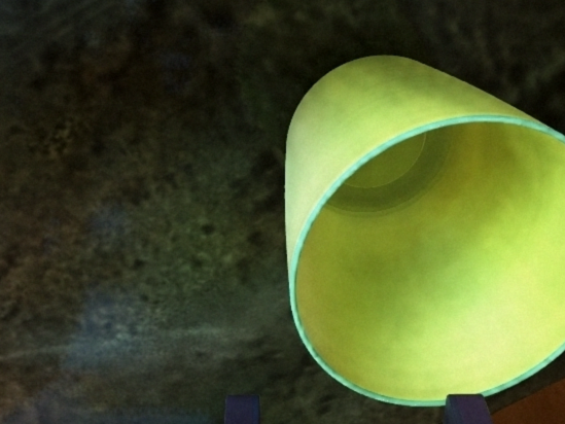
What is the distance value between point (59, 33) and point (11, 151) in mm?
41

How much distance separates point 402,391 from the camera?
7.28 inches

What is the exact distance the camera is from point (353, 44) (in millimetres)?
226

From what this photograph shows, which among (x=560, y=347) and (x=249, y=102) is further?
(x=249, y=102)

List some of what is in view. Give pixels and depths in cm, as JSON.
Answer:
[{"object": "yellow-green cup", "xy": [448, 230], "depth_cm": 23.2}]

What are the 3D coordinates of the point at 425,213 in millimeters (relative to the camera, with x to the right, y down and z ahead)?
(47, 1, 243)

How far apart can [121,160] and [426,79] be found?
0.10 m

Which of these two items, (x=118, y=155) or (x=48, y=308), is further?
(x=48, y=308)

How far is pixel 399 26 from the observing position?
225 millimetres

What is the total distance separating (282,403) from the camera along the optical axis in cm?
28.8

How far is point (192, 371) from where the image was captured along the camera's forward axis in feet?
0.90

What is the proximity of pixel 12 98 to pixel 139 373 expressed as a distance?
11.0 cm

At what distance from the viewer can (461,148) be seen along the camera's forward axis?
0.782 feet

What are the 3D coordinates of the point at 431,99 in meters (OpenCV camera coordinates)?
(0.033, -0.025, 0.162)

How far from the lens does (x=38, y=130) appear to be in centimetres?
22.6

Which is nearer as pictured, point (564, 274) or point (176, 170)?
point (564, 274)

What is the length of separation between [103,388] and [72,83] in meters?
0.12

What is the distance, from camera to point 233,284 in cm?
26.0
